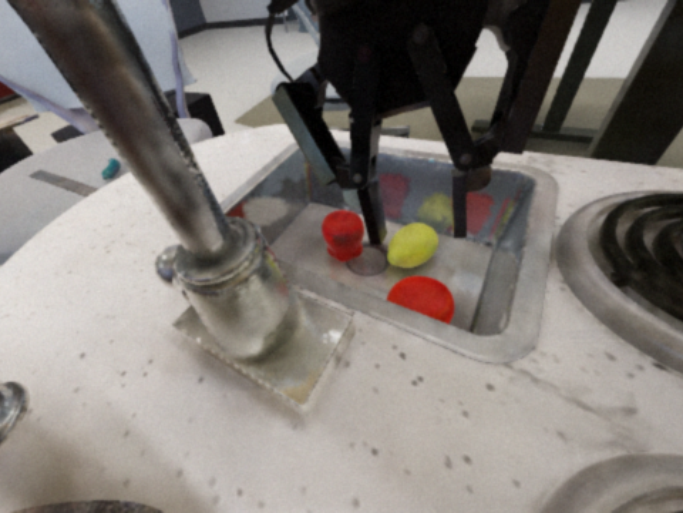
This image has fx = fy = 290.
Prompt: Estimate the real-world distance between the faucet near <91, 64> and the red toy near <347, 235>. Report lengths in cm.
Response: 20.8 cm

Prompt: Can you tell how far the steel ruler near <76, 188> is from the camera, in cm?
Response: 49.7 cm

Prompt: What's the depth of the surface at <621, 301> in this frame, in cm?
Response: 15.2 cm

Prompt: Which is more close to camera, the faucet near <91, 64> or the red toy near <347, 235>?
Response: the faucet

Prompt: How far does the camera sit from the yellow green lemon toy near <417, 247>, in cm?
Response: 25.4 cm

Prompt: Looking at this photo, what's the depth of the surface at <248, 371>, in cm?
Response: 13.5 cm

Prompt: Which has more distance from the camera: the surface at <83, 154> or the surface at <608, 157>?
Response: the surface at <83, 154>

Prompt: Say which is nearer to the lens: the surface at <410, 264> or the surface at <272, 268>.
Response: the surface at <272, 268>

